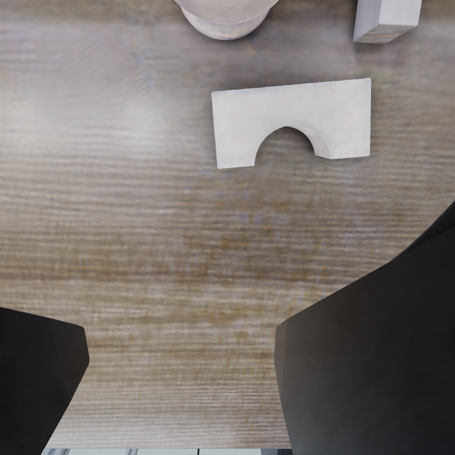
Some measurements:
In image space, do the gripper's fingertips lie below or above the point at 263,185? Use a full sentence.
In the picture, the gripper's fingertips are below the point at 263,185.

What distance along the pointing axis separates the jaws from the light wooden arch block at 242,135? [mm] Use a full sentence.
For the fingertips to be even with the light wooden arch block at 242,135, the arm must advance 69 mm.

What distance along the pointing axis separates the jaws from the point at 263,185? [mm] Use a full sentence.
For the fingertips to be even with the point at 263,185, the arm must advance 96 mm.

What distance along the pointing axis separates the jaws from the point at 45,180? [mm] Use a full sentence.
For the fingertips to be even with the point at 45,180, the arm must advance 95 mm.

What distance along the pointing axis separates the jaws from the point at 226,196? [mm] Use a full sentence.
For the fingertips to be even with the point at 226,196, the arm must advance 95 mm.

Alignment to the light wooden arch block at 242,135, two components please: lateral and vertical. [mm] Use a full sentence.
The horizontal and vertical correction to target the light wooden arch block at 242,135 is 18 mm right and 44 mm up.

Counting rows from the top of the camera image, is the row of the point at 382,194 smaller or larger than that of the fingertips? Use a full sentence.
The row number is smaller for the point at 382,194.

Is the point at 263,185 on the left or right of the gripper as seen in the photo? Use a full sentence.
In the photo, the point at 263,185 is found to the right of the gripper.

